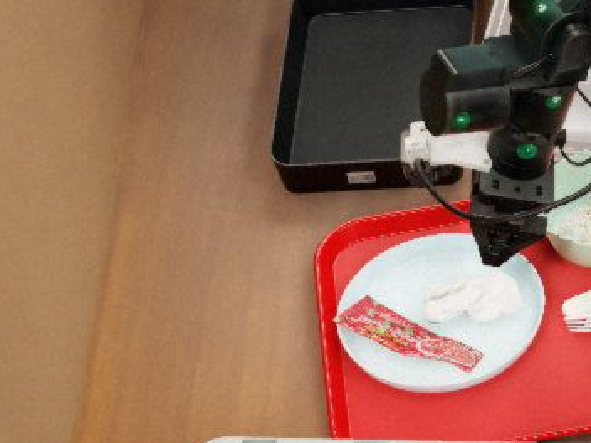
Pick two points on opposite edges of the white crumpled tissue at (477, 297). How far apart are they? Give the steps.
Actual size ≈ 8.5 cm
Edge pixels: (423, 305), (518, 291)
Apparent size = √((518 - 423)² + (305 - 291)²) = 96 px
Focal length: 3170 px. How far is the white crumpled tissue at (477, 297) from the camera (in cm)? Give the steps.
Depth = focal length × actual size / apparent size = 3170 × 8.5 / 96 = 280.7 cm
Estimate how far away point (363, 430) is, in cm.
273.8
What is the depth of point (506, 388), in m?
2.748
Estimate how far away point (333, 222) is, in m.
2.935
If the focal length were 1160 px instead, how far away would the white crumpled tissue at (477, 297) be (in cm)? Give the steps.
Depth = focal length × actual size / apparent size = 1160 × 8.5 / 96 = 102.7 cm
